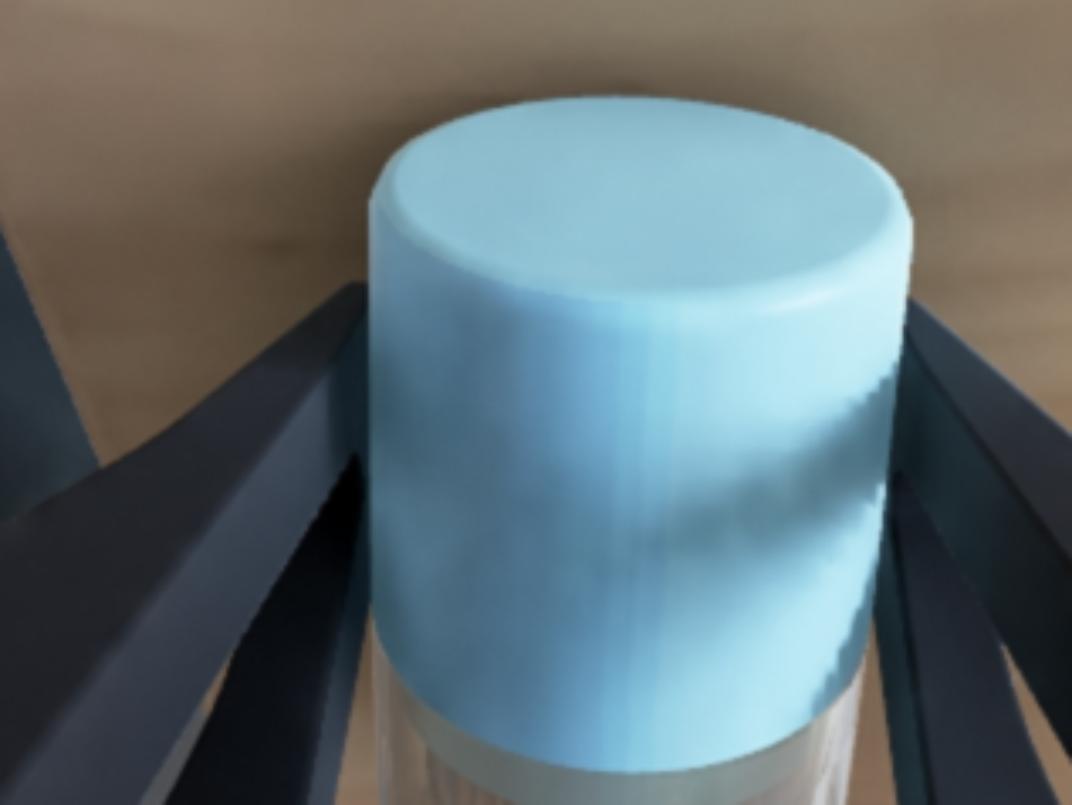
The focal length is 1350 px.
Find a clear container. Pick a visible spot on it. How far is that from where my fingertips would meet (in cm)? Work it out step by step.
Where the fingertips would meet: at (628, 344), depth ~ 11.7 cm
Clear container: at (681, 559), depth ~ 9.1 cm
Ahead = object depth - fingertip depth = 9.1 - 11.7 = -2.6 cm
Right of the fingertips ~ 0.3 cm
Down from the fingertips ~ 1.3 cm
Distance = sqrt(ahead**2 + right**2 + down**2) = sqrt((-2.6)**2 + 0.3**2 + 1.3**2) = 2.9 cm
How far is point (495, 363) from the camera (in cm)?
8.7
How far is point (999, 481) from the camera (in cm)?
8.0
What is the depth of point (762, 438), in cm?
8.8
